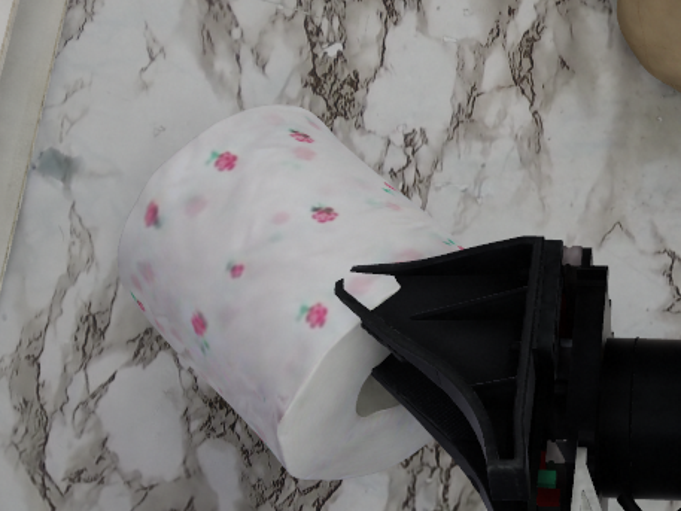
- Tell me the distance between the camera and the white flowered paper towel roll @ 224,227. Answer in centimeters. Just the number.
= 88.7
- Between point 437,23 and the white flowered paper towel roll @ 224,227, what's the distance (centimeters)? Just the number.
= 27.7
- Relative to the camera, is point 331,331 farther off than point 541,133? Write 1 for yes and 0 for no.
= 0
